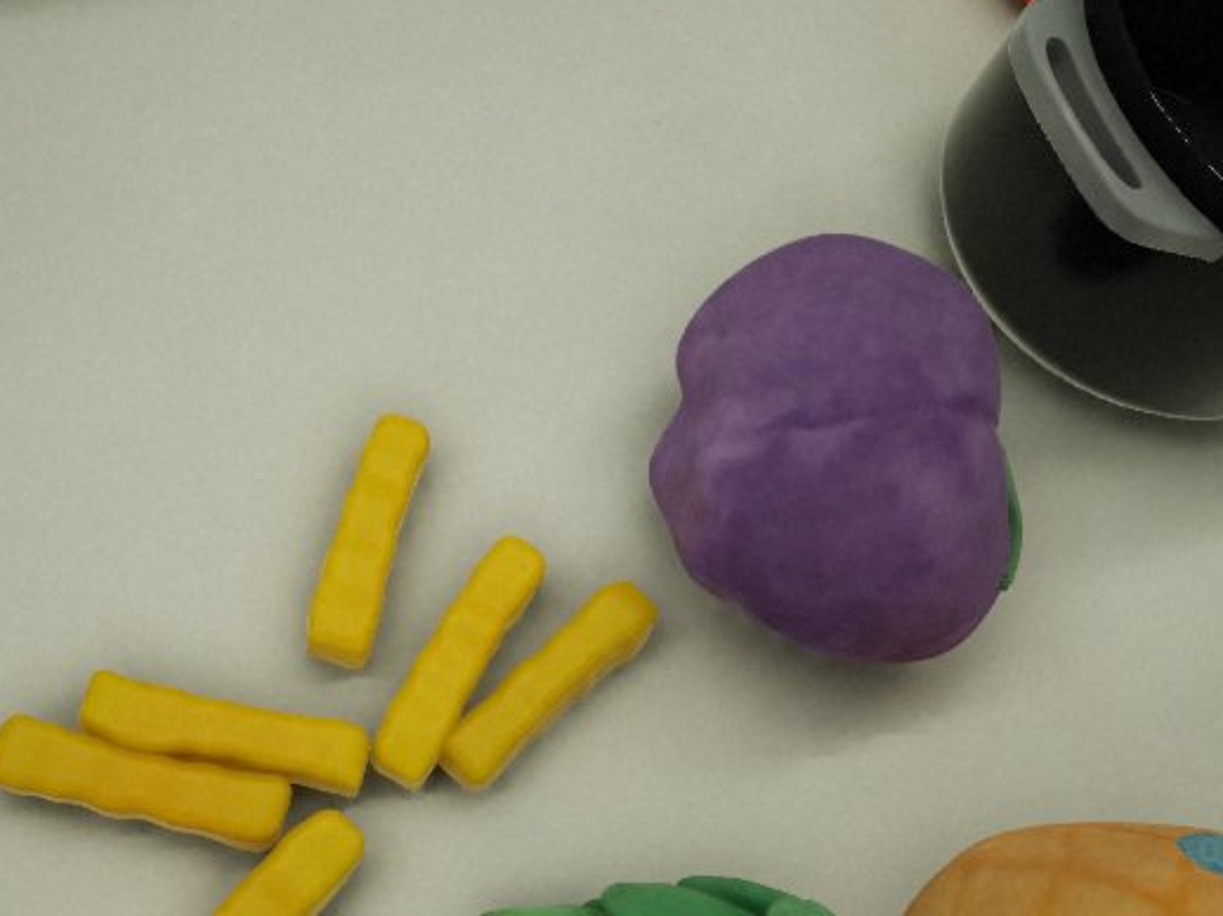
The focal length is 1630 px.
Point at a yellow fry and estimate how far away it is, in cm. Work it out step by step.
Position in the image: (449, 664)
Edge pixels: (388, 776), (524, 541)
Apparent size = √((524 - 388)² + (776 - 541)²) = 272 px
True size ≈ 5.3 cm
Depth = focal length × true size / apparent size = 1630 × 5.3 / 272 = 31.8 cm
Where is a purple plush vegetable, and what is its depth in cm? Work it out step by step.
Position in the image: (815, 352)
Edge pixels: (799, 238), (857, 660)
Apparent size = √((857 - 799)² + (660 - 238)²) = 426 px
True size ≈ 8.4 cm
Depth = focal length × true size / apparent size = 1630 × 8.4 / 426 = 32.1 cm
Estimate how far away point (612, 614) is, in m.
0.32
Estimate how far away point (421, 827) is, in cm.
30.9
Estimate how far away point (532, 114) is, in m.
0.38
